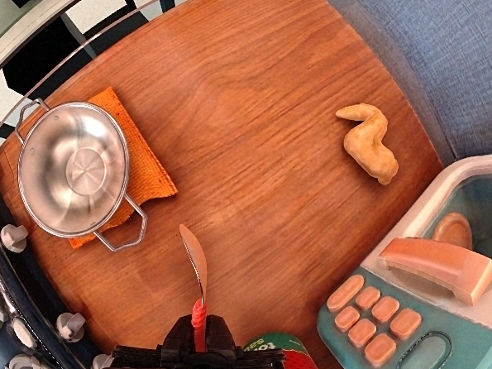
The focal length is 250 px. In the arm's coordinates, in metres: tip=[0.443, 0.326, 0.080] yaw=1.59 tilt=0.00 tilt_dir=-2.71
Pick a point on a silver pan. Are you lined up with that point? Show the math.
Silver pan: pixel (78, 144)
Spot straight below the gripper: (201, 309)
Error right in the picture ≈ -0.100 m
Error up in the picture ≈ 0.137 m
Picture right, in the arm's axes = (cos(yaw), sin(yaw)) = (cos(1.59), sin(1.59)) = (-0.019, 1.000)
Picture up, in the arm's axes = (-sin(yaw), cos(yaw)) = (-1.000, -0.019)
Move = error right · picture right + error up · picture up = -0.100 · (-0.019, 1.000) + 0.137 · (-1.000, -0.019) = (-0.135, -0.103) m
Goal = tip + move = (0.443, 0.326) + (-0.135, -0.103) = (0.308, 0.223) m
Length of the move = √((-0.135)² + (-0.103)²) = 0.170 m
Lined up (within 0.02 m)? 0.170 ≥ 0.02, so no
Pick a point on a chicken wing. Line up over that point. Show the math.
Chicken wing: pixel (379, 167)
Spot straight below the gripper: (201, 309)
Error right in the picture ≈ 0.144 m
Error up in the picture ≈ 0.115 m
Picture right, in the arm's axes = (cos(yaw), sin(yaw)) = (cos(1.59), sin(1.59)) = (-0.019, 1.000)
Picture up, in the arm's axes = (-sin(yaw), cos(yaw)) = (-1.000, -0.019)
Move = error right · picture right + error up · picture up = 0.144 · (-0.019, 1.000) + 0.115 · (-1.000, -0.019) = (-0.118, 0.142) m
Goal = tip + move = (0.443, 0.326) + (-0.118, 0.142) = (0.325, 0.468) m
Length of the move = √((-0.118)² + 0.142²) = 0.185 m
Lined up to begin with (within 0.02 m)? 0.185 ≥ 0.02, so no
